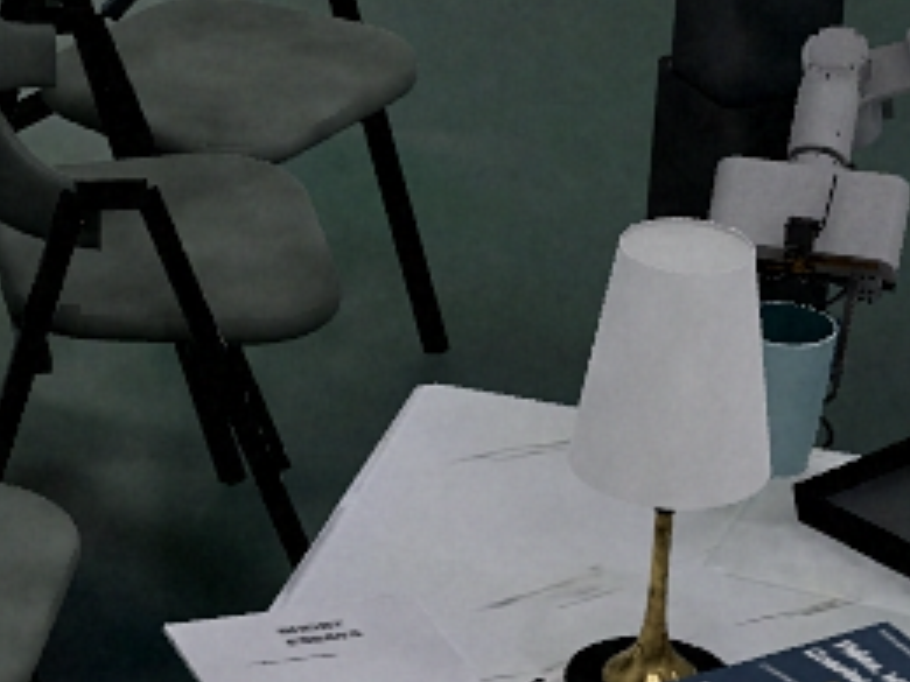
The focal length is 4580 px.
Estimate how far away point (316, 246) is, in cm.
504.2
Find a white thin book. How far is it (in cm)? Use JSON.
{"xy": [278, 673], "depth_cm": 355.8}
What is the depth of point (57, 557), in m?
4.379
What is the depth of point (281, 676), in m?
3.553
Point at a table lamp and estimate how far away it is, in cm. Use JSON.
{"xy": [659, 341], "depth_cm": 336.2}
